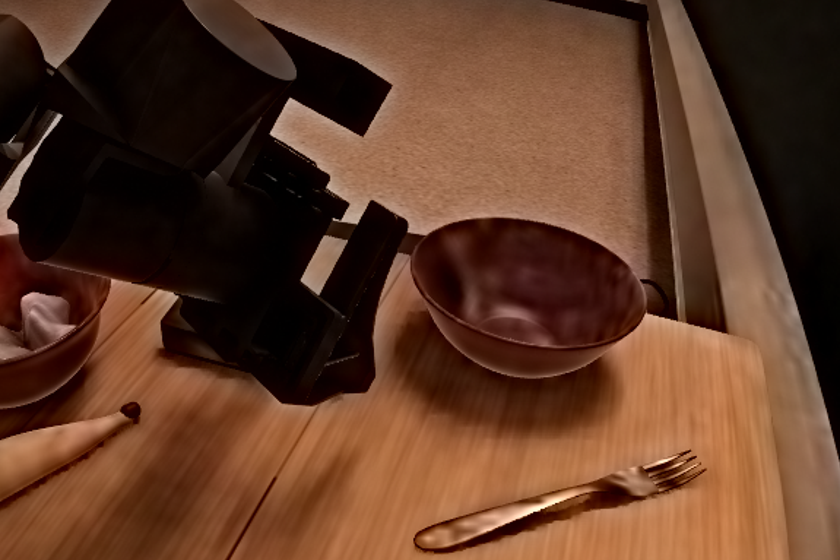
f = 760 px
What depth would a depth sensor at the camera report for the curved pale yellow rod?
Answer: 0.349 m.
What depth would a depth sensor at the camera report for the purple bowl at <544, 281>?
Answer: 0.572 m.
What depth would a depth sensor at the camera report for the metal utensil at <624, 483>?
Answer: 0.436 m.
